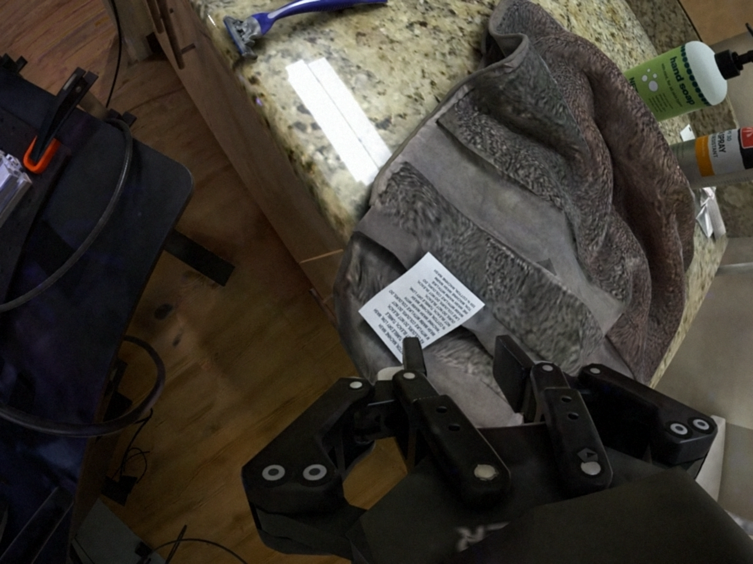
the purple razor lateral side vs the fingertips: Left
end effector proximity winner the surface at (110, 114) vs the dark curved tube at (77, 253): The dark curved tube at (77, 253)
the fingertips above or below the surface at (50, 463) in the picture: Above
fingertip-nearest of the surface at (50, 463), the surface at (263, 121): The surface at (263, 121)
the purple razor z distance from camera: 18.4 centimeters
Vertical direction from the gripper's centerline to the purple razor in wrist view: Up
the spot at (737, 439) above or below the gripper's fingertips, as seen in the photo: Below
